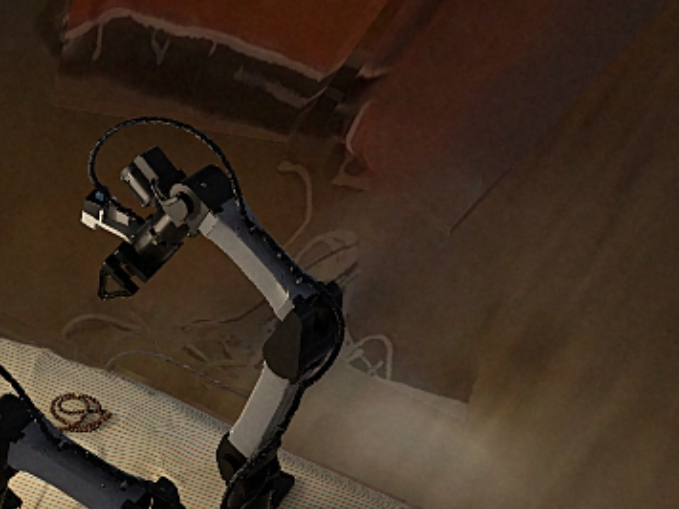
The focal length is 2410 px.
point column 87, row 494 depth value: 3.0 m
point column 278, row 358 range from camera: 3.3 m
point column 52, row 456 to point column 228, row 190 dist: 0.5 m
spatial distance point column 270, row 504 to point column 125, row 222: 0.5 m
